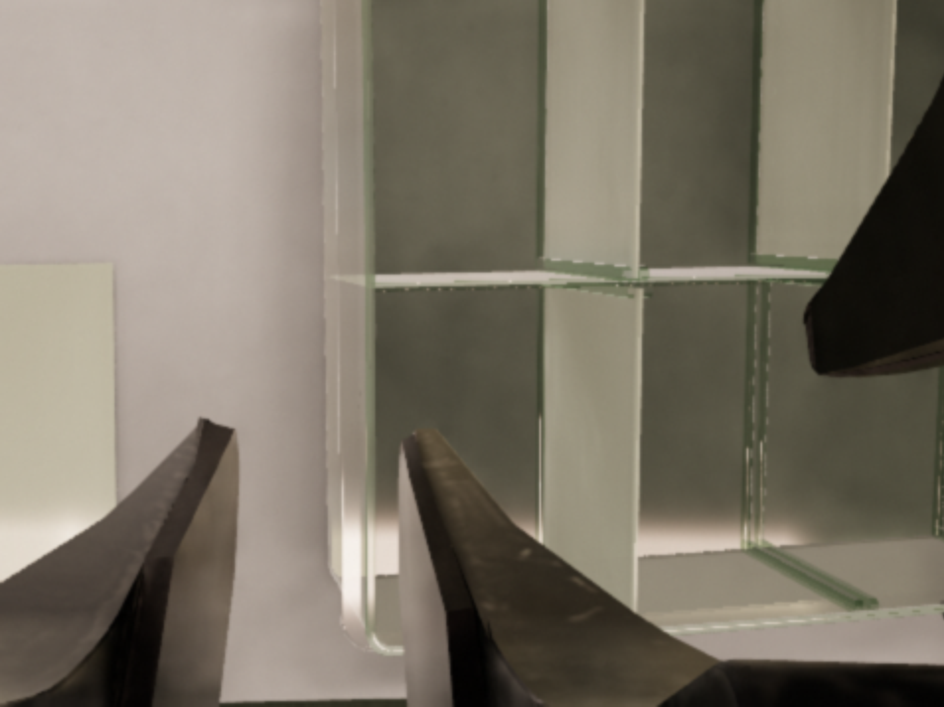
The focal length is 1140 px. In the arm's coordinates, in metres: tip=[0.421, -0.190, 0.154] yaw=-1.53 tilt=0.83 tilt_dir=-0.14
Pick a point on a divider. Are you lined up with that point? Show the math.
Divider: pixel (577, 101)
Where the gripper would land if lowered vertically: (234, 352)
Error right in the picture ≈ 0.063 m
Error up in the picture ≈ 0.049 m
Picture right, in the arm's axes = (cos(yaw), sin(yaw)) = (cos(-1.53), sin(-1.53)) = (0.041, -0.999)
Picture up, in the arm's axes = (-sin(yaw), cos(yaw)) = (0.999, 0.041)
Move = error right × picture right + error up × picture up = 0.063 × (0.041, -0.999) + 0.049 × (0.999, 0.041) = (0.052, -0.061) m
New position = tip + move = (0.421, -0.190) + (0.052, -0.061) = (0.473, -0.251) m
Distance to move = √(0.052² + (-0.061)²) = 0.080 m
Lined up (within 0.02 m)? 0.080 ≥ 0.02, so no
